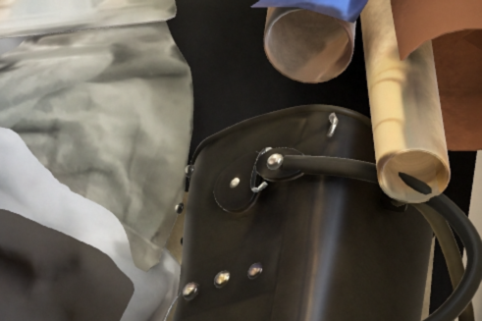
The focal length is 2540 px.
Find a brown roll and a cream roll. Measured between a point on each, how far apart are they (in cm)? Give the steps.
Brown roll: at (291, 39), depth ≈ 181.8 cm
Cream roll: at (409, 80), depth ≈ 173.9 cm
Offset in the image plane ≈ 8.4 cm
Depth offset = 181.8 − 173.9 = 7.9 cm
Distance = √(offset in the image plane² + depth offset²) = √(8.4² + 7.9²) = 11.5 cm
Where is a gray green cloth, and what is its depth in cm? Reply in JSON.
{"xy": [99, 138], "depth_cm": 192.9}
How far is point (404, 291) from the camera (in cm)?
180.8
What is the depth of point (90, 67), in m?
1.961
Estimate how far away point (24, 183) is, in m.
1.920
